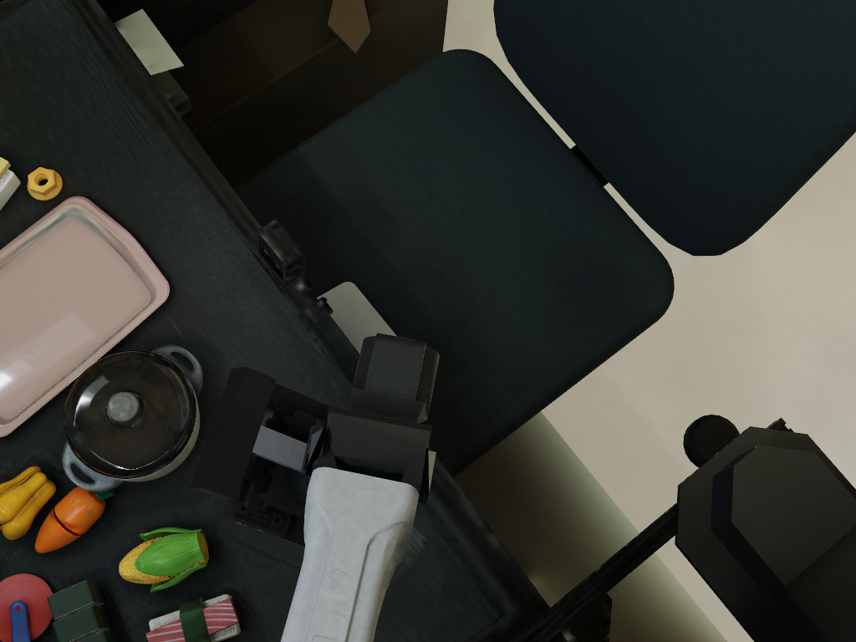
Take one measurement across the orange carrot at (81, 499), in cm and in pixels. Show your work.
Physical size ~ 3.5 cm
Edges: (71, 490), (99, 517)
Size in pixels = sqrt((99 - 71)**2 + (517 - 490)**2) = 39 px
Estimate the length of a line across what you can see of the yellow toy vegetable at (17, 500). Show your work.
Physical size ~ 3.3 cm
Edges: (6, 492), (36, 514)
Size in pixels = sqrt((36 - 6)**2 + (514 - 492)**2) = 37 px
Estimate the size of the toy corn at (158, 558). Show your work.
Physical size ~ 5.6 cm
Edges: (134, 565), (199, 547)
Size in pixels = sqrt((199 - 134)**2 + (565 - 547)**2) = 67 px
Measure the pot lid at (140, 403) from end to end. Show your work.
Physical size ~ 11.5 cm
Edges: (81, 462), (177, 367)
Size in pixels = sqrt((177 - 81)**2 + (462 - 367)**2) = 135 px
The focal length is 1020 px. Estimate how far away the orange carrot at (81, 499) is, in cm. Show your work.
Depth = focal length * physical size / size in pixels = 1020 * 3.5 / 39 = 91.5 cm
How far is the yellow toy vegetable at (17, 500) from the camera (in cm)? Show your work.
Depth = focal length * physical size / size in pixels = 1020 * 3.3 / 37 = 91.0 cm
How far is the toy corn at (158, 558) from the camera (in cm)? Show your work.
Depth = focal length * physical size / size in pixels = 1020 * 5.6 / 67 = 85.3 cm
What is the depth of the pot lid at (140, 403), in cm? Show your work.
Depth = focal length * physical size / size in pixels = 1020 * 11.5 / 135 = 86.9 cm
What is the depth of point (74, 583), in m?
0.918
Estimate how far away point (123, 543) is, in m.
0.930
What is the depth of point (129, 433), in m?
0.890
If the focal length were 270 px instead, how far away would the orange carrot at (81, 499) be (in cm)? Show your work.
Depth = focal length * physical size / size in pixels = 270 * 3.5 / 39 = 24.2 cm
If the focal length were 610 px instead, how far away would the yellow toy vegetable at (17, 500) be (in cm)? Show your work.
Depth = focal length * physical size / size in pixels = 610 * 3.3 / 37 = 54.4 cm
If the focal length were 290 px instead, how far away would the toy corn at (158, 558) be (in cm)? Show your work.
Depth = focal length * physical size / size in pixels = 290 * 5.6 / 67 = 24.2 cm
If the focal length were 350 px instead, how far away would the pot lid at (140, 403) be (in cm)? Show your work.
Depth = focal length * physical size / size in pixels = 350 * 11.5 / 135 = 29.8 cm
